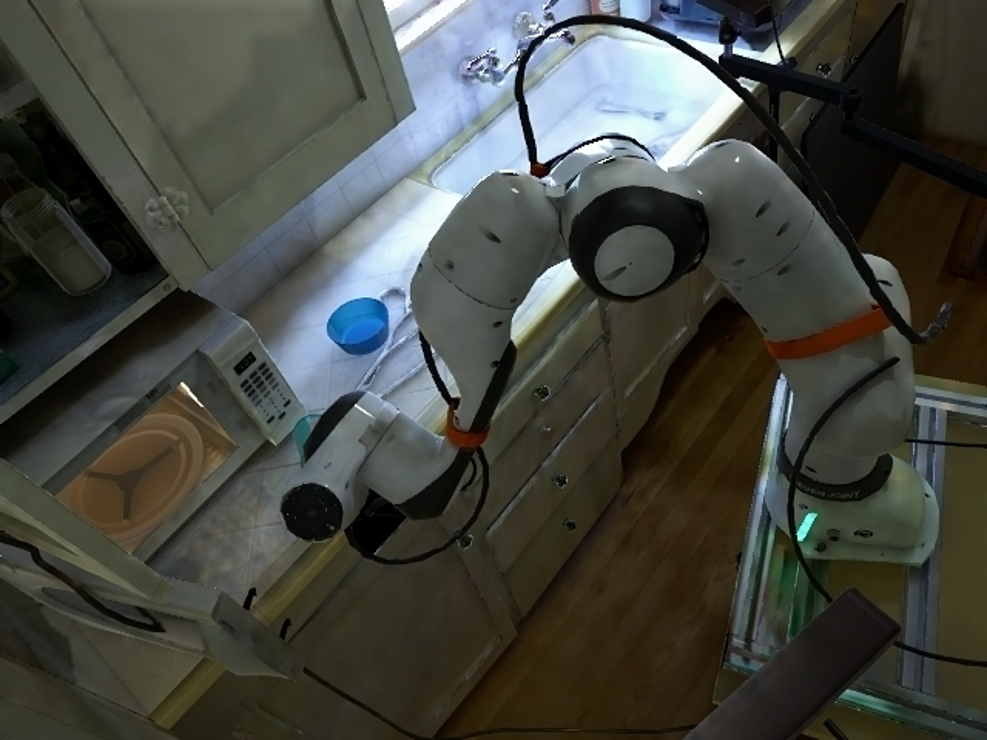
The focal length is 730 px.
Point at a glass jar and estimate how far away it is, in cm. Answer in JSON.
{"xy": [28, 227], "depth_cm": 95.2}
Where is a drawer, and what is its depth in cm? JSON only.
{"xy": [529, 568], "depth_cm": 177.9}
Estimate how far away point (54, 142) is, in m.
0.91
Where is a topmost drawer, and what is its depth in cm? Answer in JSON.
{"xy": [579, 333], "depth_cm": 147.7}
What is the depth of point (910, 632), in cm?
94.0
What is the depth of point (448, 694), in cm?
172.1
